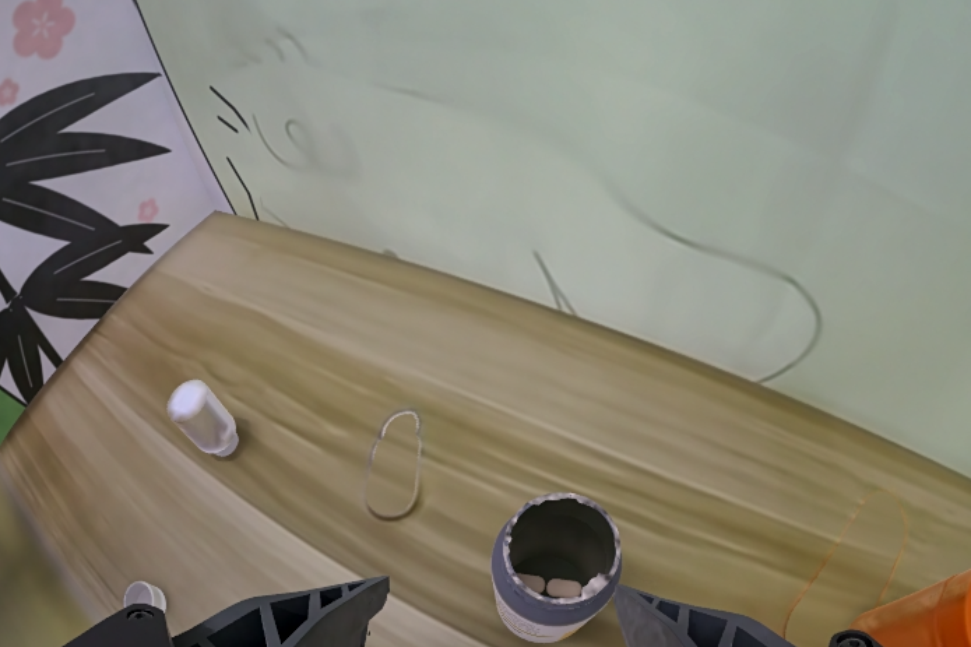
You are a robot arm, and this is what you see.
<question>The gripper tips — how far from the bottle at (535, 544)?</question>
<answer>About 0.131 m.</answer>
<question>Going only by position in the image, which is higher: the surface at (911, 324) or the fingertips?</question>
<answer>The surface at (911, 324).</answer>
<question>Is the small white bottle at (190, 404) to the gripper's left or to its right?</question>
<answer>Left.</answer>
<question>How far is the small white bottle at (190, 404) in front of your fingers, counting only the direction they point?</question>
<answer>About 0.140 m.</answer>
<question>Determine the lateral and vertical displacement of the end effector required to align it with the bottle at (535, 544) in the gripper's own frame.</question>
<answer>Right: 0.013 m / down: 0.038 m.</answer>
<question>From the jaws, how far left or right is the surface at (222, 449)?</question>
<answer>Left: 0.193 m.</answer>
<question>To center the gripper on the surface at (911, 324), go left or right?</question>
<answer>Right.</answer>
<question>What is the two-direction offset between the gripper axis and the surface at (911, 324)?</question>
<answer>Right: 0.245 m / up: 0.079 m.</answer>
